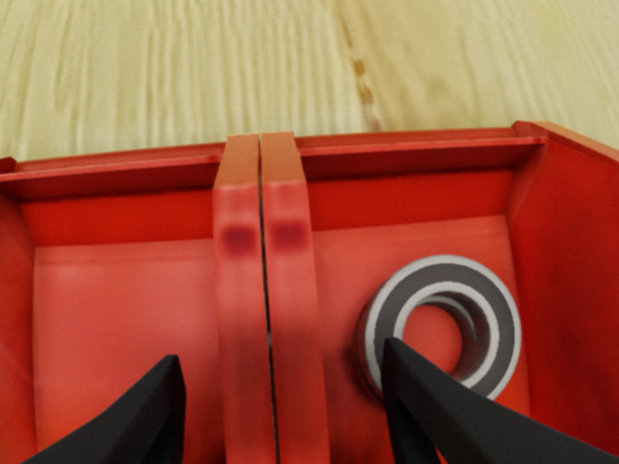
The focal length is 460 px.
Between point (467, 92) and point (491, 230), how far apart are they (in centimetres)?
6.6

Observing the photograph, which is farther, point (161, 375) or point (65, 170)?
point (65, 170)

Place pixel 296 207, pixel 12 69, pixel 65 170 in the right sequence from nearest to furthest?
1. pixel 296 207
2. pixel 65 170
3. pixel 12 69

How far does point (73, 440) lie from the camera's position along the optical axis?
0.205ft

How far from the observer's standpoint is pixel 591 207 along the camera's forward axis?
4.85 inches

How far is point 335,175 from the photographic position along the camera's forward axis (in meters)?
0.161

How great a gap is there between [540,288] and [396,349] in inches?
3.45

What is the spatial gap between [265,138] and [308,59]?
0.073 m

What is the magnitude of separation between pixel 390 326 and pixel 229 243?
0.218 feet

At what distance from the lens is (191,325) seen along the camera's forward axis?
0.162m

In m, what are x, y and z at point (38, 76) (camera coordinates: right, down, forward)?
(-0.133, -0.074, 0.187)

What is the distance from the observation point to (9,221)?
0.146 meters

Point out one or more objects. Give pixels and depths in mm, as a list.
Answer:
- silver black bearing [449, 281]: 144 mm

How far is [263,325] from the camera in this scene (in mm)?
93

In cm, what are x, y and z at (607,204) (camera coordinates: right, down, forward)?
(8.8, -0.6, 11.6)

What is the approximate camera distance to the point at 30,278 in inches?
6.27

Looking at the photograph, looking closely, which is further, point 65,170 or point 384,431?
point 384,431

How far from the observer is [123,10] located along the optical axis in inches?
7.78
